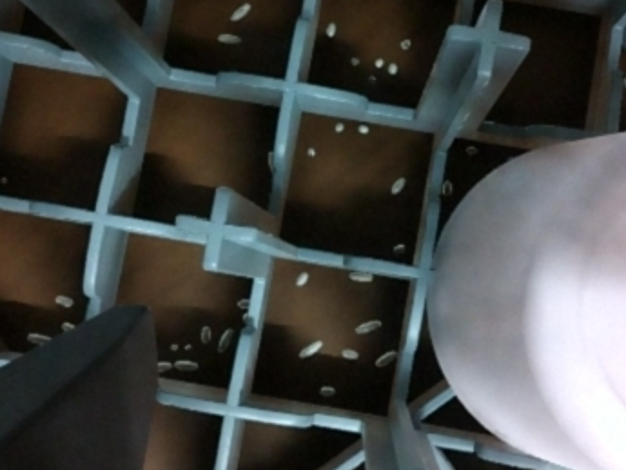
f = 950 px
Point <347, 245>: how much farther than point <554, 371>?
(1) 0.685 meters (2) 0.366 meters (3) 0.105 meters (4) 0.196 meters
3
Point <354, 381> or point <262, 233>: which one is nearer the camera?
(1) point <262, 233> (2) point <354, 381>
1
how far between point <347, 245> and point <127, 320>
(1) 0.144 meters (2) 0.286 meters
1
From this vantage point, how far off is point <576, 77>?
(1) 0.140 meters (2) 0.081 meters (3) 0.418 meters (4) 0.242 meters
4
Which is nearer in depth, point <414, 11> or point <127, 320>?
(1) point <414, 11> (2) point <127, 320>
2
Estimate the true distance between point <576, 77> and point <554, 371>.
(1) 0.062 meters (2) 0.125 meters
2
